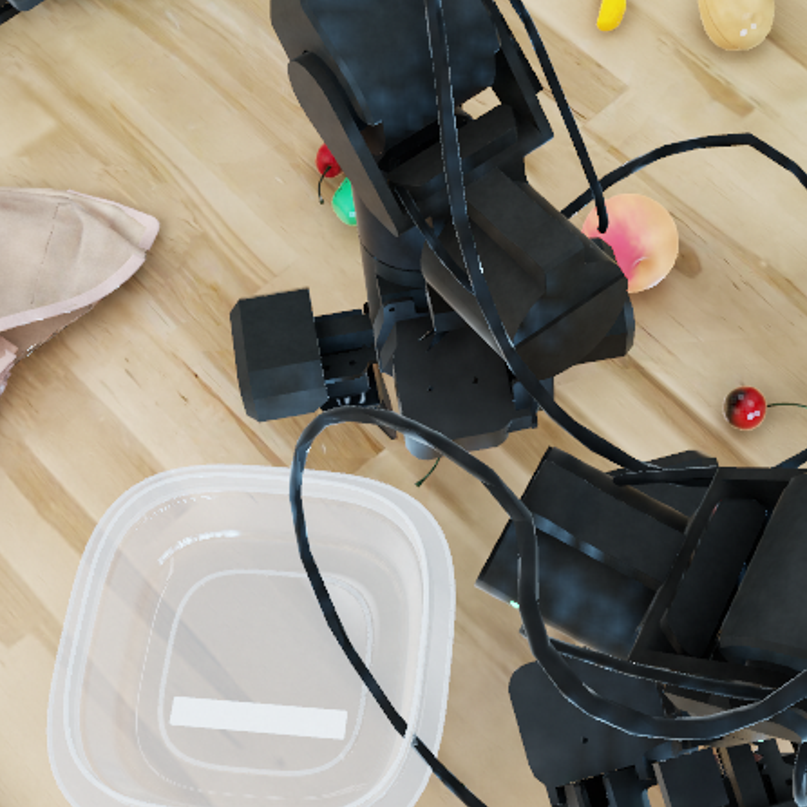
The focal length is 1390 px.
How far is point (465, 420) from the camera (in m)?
0.596
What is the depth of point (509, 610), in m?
0.695
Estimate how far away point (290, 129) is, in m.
0.827
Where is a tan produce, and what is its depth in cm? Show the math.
Position in the image: (750, 11)
Opposite edges: (698, 6), (773, 6)
Span in pixels = 773 - 698 = 75 px
Real span: about 4.5 cm
Depth = focal length * real span / span in pixels = 1390 * 4.5 / 75 = 83.4 cm
